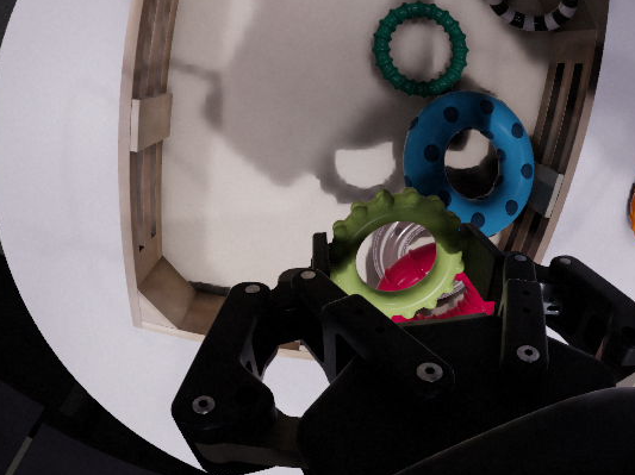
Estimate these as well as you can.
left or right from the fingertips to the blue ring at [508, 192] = right
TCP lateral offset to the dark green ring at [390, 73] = right: 0.8 cm
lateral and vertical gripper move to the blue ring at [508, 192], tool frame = right: 8.3 cm / up: 1.2 cm
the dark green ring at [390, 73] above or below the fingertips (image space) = above
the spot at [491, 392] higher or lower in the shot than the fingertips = lower
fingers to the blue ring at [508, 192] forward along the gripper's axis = 3.6 cm
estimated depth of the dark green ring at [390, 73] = 20.0 cm
